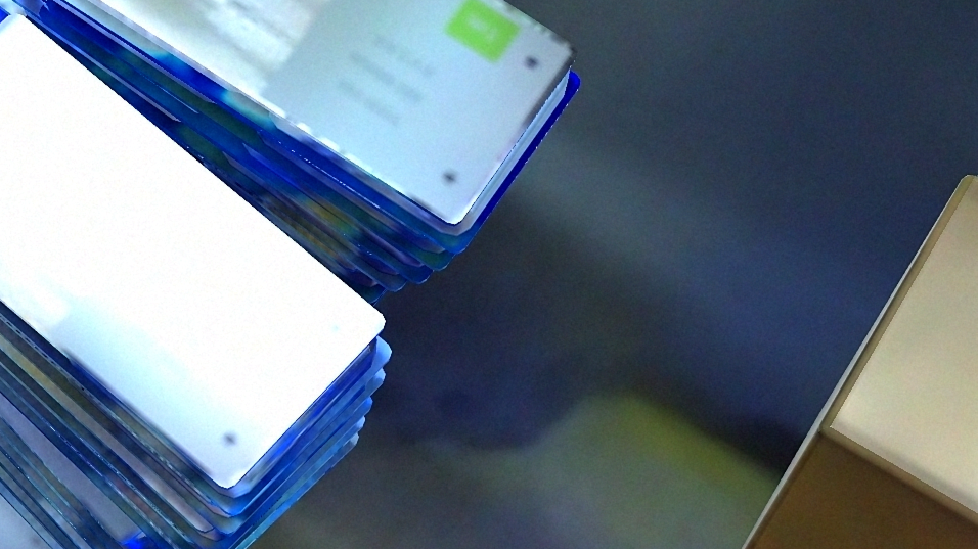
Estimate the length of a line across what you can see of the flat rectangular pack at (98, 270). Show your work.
True size ≈ 6.8 cm
Opposite edges: (42, 336), (194, 158)
Apparent size = √((194 - 42)² + (336 - 158)²) = 234 px
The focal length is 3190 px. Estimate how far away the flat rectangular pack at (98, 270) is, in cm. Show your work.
Depth = focal length · true size / apparent size = 3190 · 6.8 / 234 = 92.7 cm
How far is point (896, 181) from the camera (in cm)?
119.0
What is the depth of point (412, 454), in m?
1.135
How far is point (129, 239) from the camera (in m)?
0.891
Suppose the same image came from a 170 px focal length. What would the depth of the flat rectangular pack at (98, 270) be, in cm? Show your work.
Depth = focal length · true size / apparent size = 170 · 6.8 / 234 = 4.9 cm
